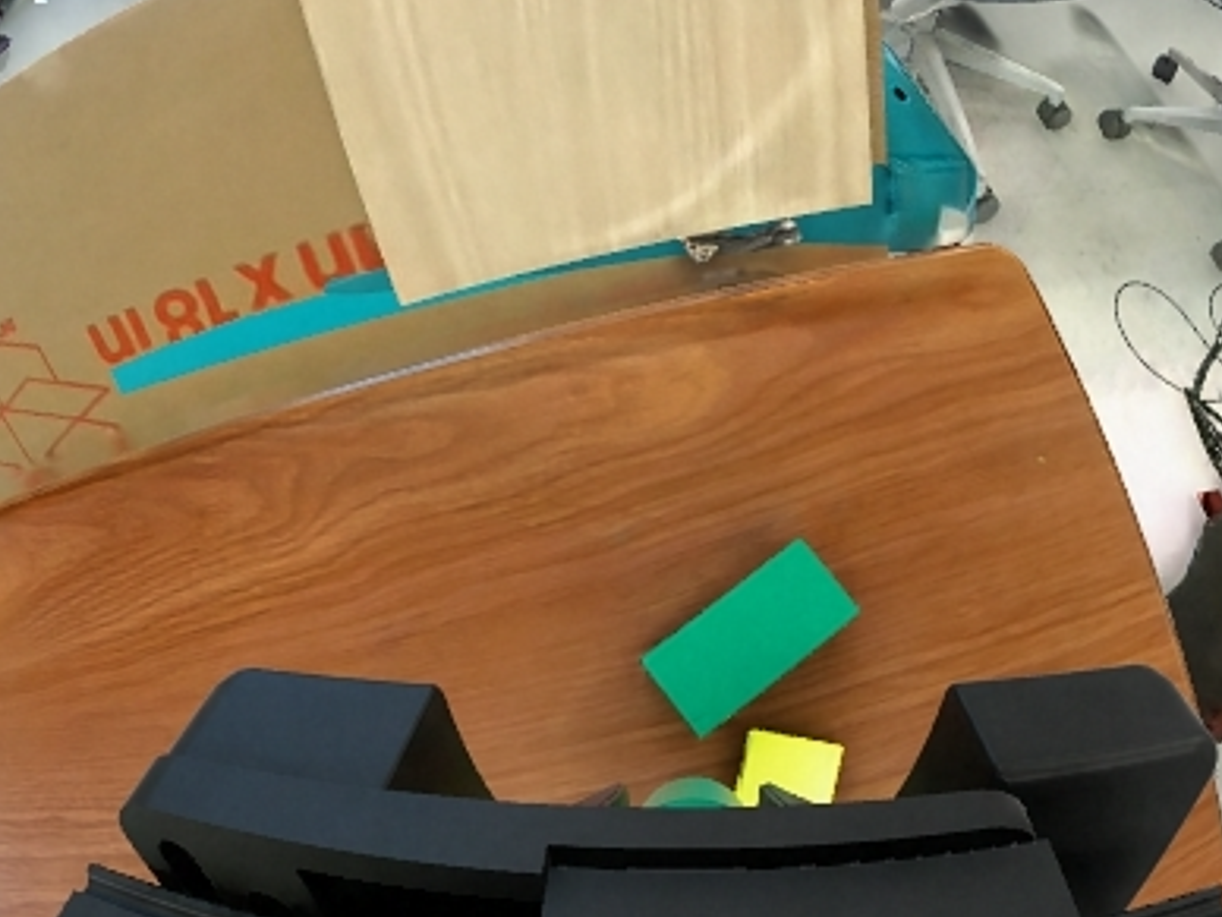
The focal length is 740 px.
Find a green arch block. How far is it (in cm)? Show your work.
Location: (760, 631)
Endpoints: (670, 699), (831, 576)
Size in the image = sqrt((831 - 670)^2 + (699 - 576)^2) = 203 px
True size ≈ 5.9 cm
Distance = focal length * true size / size in the image = 740 * 5.9 / 203 = 21.5 cm
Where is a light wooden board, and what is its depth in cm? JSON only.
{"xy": [647, 118], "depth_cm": 27.2}
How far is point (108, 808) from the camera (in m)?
0.210
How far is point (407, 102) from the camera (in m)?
0.248
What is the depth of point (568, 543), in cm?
24.6
